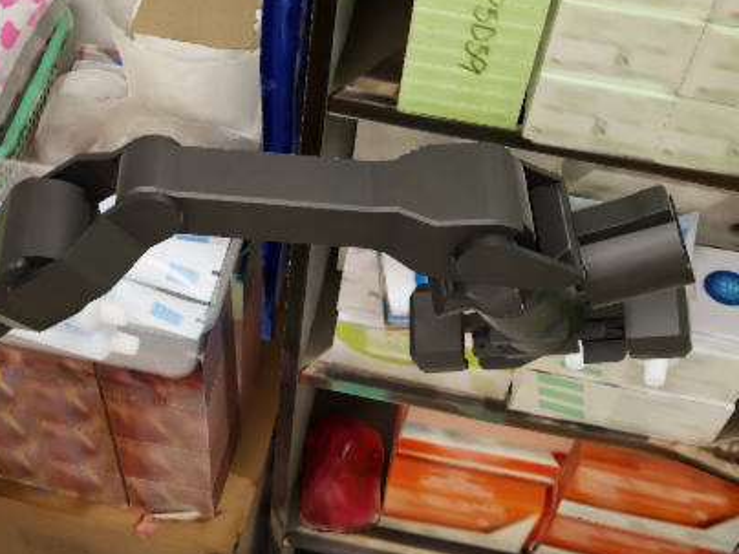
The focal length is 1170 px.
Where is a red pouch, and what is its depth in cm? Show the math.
Position in the image: (353, 487)
Edge pixels: (337, 531), (345, 415)
Size in the image = √((345 - 337)² + (531 - 415)²) = 116 px
Actual size ≈ 13.3 cm
Distance from the camera = focal length · actual size / size in the image = 1170 · 13.3 / 116 = 134.1 cm
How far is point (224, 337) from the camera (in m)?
1.092
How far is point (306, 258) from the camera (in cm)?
94.7
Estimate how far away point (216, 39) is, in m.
1.018
